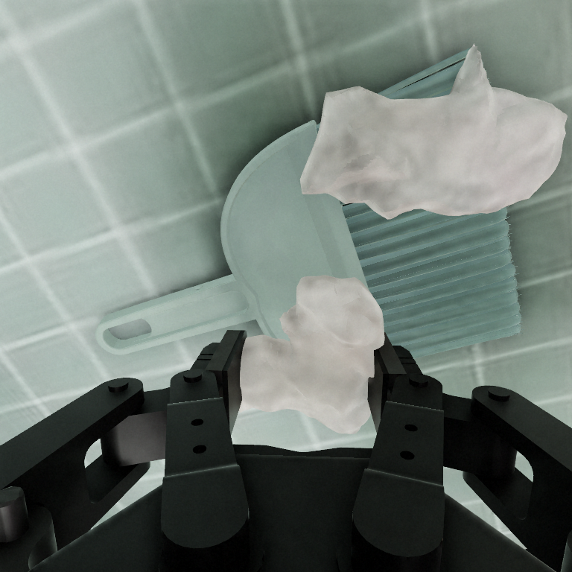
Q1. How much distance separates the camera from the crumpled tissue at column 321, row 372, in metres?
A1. 0.141

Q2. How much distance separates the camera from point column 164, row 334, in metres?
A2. 0.207

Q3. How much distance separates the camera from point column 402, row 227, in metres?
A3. 0.172

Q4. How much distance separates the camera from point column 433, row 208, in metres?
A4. 0.143

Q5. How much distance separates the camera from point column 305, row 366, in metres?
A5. 0.142

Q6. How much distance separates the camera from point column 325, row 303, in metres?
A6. 0.133

